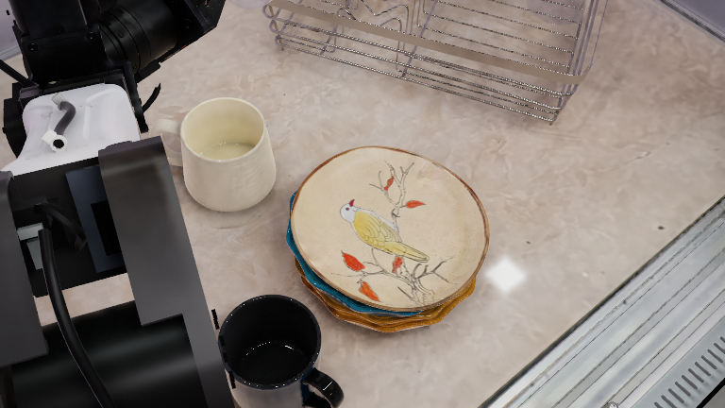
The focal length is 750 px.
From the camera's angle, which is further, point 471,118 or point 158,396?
point 471,118

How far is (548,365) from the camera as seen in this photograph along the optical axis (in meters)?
0.743

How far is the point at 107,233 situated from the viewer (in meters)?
0.320

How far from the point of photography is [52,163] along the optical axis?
315 millimetres

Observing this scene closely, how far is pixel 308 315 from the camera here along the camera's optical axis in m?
0.670

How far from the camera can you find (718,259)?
835 millimetres

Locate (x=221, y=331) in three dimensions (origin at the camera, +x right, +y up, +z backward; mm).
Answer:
(-122, -111, -653)

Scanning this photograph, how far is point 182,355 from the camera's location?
0.293m

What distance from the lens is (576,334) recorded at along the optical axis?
764 mm

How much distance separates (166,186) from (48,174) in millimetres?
54

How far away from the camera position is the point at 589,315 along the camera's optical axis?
2.602ft

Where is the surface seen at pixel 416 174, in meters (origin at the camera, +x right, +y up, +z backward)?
(0.058, 0.032, -0.806)

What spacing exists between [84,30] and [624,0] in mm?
828

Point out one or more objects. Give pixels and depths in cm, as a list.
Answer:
- cream mug (220, 175): 78.0 cm
- cream plate (408, 228): 76.9 cm
- metal wire dish rack (357, 25): 86.2 cm

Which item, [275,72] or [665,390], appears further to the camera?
[275,72]

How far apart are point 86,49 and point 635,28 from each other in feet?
2.601

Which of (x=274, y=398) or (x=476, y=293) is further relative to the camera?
(x=476, y=293)

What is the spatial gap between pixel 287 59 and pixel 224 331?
17.29 inches
